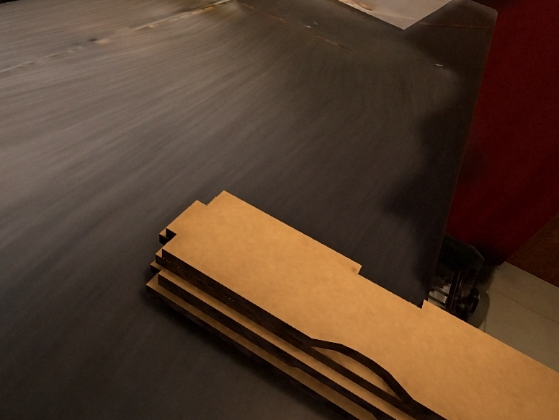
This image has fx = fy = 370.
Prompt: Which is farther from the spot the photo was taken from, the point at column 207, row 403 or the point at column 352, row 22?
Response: the point at column 352, row 22

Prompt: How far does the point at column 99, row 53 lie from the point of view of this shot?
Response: 6 in

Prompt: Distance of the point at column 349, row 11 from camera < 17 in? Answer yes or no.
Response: yes

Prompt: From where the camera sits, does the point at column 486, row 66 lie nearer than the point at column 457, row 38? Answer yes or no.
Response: no

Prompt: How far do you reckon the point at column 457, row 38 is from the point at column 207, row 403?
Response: 12 in

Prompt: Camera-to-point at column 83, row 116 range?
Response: 5 in

